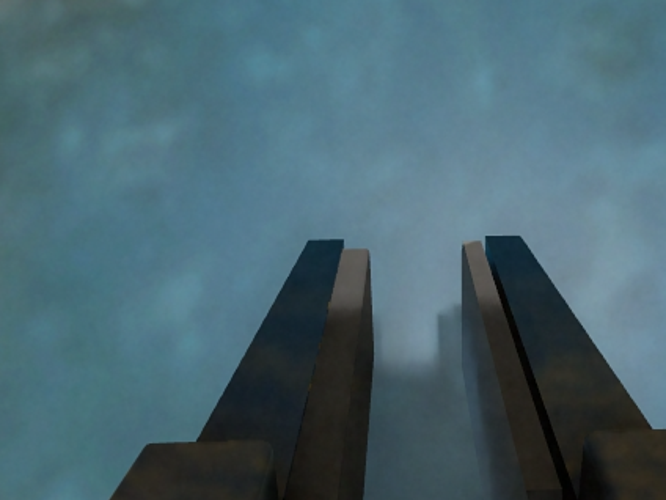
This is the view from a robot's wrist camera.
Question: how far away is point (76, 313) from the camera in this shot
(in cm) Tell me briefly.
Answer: 13.0 centimeters, roughly.

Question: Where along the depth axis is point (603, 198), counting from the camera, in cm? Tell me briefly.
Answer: Around 11.8 centimeters.

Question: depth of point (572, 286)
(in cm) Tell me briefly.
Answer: Roughly 11.6 centimeters.

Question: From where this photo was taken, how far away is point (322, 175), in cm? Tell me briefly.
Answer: Approximately 12.7 centimeters.

